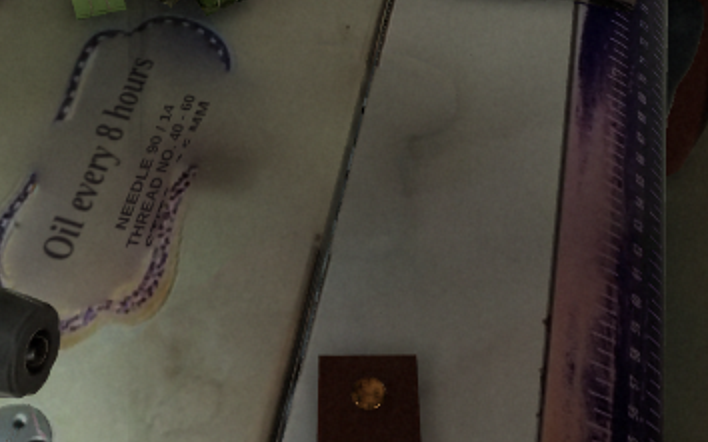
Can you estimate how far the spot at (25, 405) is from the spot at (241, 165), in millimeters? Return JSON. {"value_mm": 105}
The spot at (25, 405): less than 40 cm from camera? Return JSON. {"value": true}
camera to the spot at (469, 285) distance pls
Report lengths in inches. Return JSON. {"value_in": 11.1}
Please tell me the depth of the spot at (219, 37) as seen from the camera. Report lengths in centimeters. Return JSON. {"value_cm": 33.8}
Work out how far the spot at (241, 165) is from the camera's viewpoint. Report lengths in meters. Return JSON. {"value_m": 0.306}
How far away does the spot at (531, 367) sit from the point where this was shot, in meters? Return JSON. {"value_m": 0.267}
